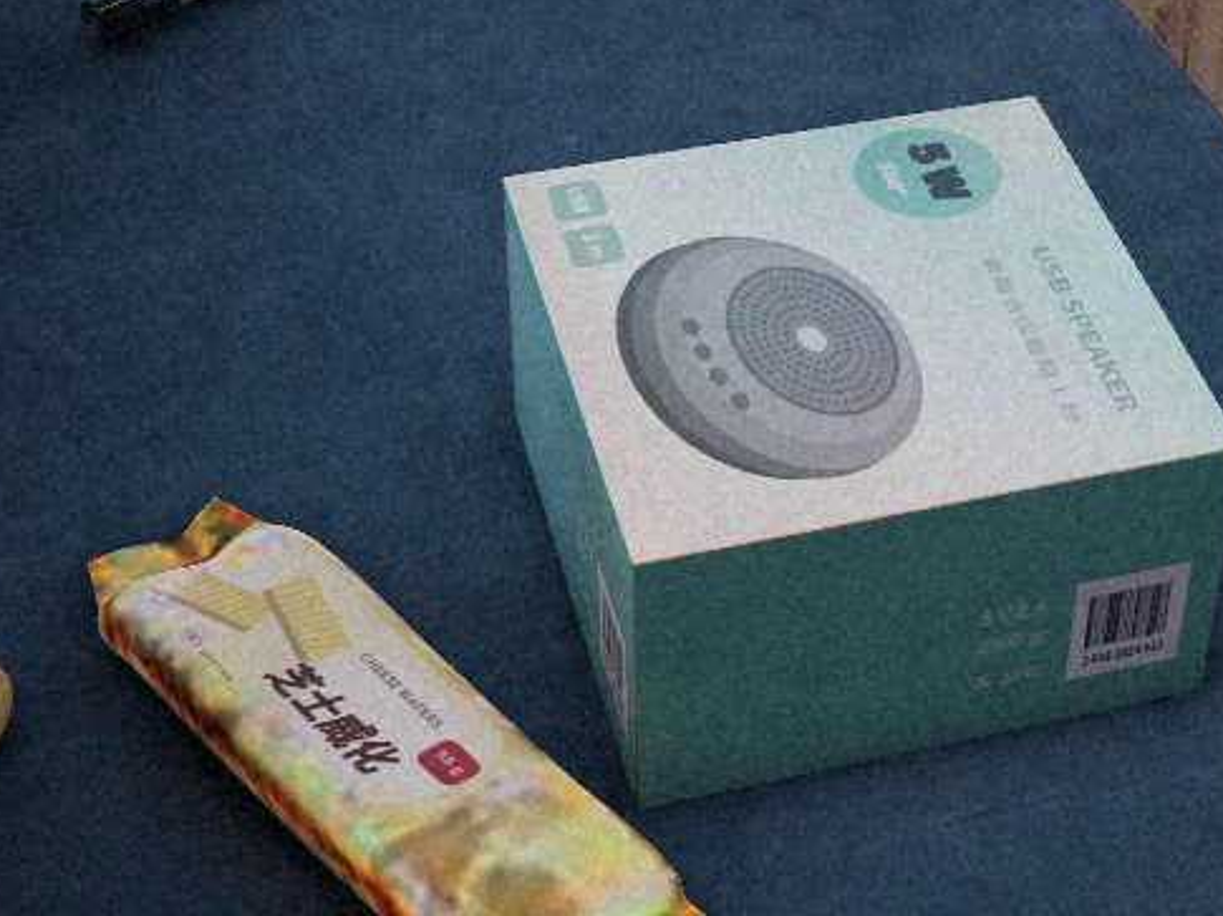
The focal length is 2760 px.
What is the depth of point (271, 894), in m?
0.711
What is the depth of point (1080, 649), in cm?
74.5
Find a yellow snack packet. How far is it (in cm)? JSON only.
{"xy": [487, 793], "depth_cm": 69.9}
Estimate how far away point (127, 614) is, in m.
0.749
